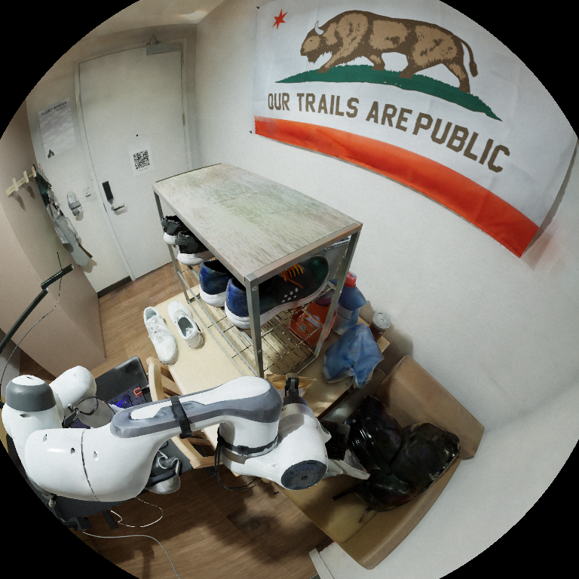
Q: Work out how far the surface at <332, 485> is from the camera's viewpoint.
A: 74.7 centimetres
Q: Find out if the blue plastic bag at <341, 359> is farther than 40 centimetres from the camera
A: yes
Q: For this image, is the metal shoe rack at <297, 225> less than 20 centimetres away from the camera?
A: no
Q: How far is the black bag at <371, 422> from me, looking through this camera?
A: 74.2 centimetres
Q: Work out whether the surface at <430, 496> or the surface at <306, 458> is the more distant one.
A: the surface at <430, 496>
Q: Which is closest to the camera between the surface at <81, 381> and the surface at <348, 410>?
A: the surface at <81, 381>
Q: Compute the depth of the surface at <226, 503> in camera coordinates.
A: 90.9 centimetres
